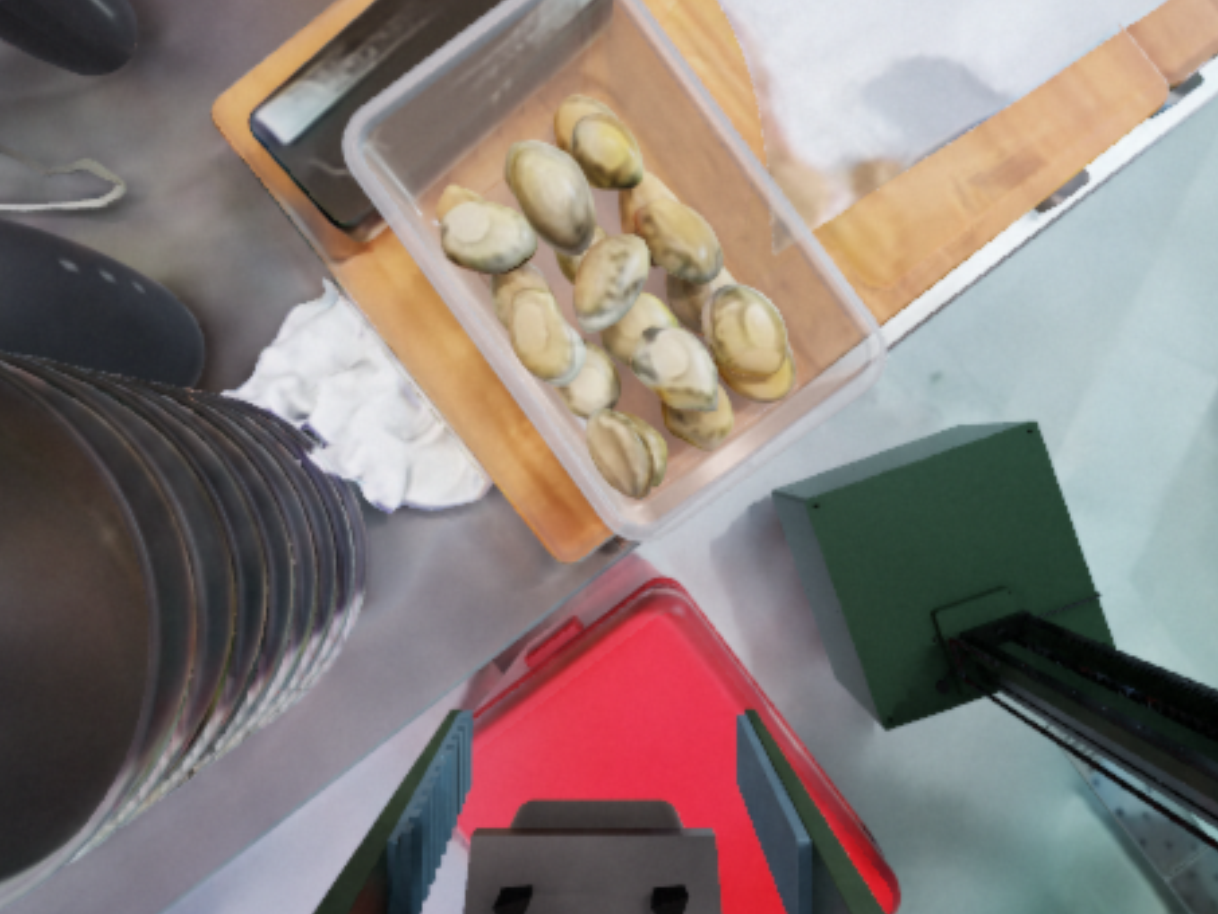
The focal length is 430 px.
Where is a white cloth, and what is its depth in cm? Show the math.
Pixel: (323, 353)
Edges: (274, 336), (473, 500)
Size in the image = √((473 − 274)² + (500 − 336)²) = 258 px
True size ≈ 18.9 cm
Distance from the camera = focal length × true size ÷ size in the image = 430 × 18.9 ÷ 258 = 31.5 cm
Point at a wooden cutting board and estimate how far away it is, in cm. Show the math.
Pixel: (1012, 159)
Edges: (970, 129), (1026, 212)
Size in the image = √((1026 − 970)² + (212 − 129)²) = 100 px
True size ≈ 6.3 cm
Distance from the camera = focal length × true size ÷ size in the image = 430 × 6.3 ÷ 100 = 27.1 cm
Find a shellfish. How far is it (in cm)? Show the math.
Pixel: (611, 294)
Edges: (584, 330), (632, 234)
Size in the image = √((632 − 584)² + (330 − 234)²) = 107 px
True size ≈ 6.1 cm
Distance from the camera = focal length × true size ÷ size in the image = 430 × 6.1 ÷ 107 = 24.5 cm
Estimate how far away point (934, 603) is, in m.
0.895
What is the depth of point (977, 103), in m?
0.274
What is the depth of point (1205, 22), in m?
0.279
